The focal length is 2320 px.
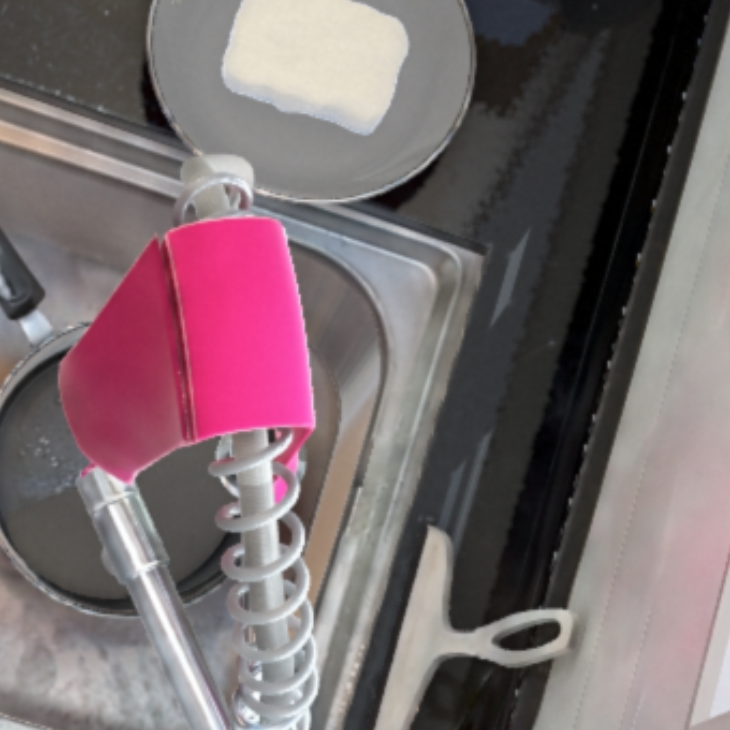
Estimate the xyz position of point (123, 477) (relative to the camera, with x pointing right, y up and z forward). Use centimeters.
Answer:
(-9.5, -4.5, 91.4)

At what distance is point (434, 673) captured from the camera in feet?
4.467

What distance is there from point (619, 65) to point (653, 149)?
0.084 meters

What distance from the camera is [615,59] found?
148.5 centimetres

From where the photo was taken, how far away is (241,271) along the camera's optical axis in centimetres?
80.6

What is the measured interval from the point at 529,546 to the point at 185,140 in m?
0.318

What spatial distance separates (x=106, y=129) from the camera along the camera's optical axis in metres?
1.439

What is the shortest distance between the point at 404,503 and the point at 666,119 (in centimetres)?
28.3

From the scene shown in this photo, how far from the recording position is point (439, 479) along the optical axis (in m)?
1.393

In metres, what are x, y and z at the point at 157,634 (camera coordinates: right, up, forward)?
(-0.101, -0.131, 1.129)

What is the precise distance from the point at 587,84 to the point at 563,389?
0.664 feet

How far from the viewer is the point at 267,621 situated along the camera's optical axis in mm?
838

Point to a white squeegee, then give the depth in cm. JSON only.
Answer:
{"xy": [436, 638], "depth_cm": 131.6}

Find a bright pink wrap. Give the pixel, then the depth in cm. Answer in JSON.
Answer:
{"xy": [125, 391], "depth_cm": 84.7}

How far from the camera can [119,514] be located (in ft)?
3.732

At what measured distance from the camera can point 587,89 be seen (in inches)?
58.11

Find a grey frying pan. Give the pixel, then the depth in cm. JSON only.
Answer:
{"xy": [413, 134], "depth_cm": 144.3}
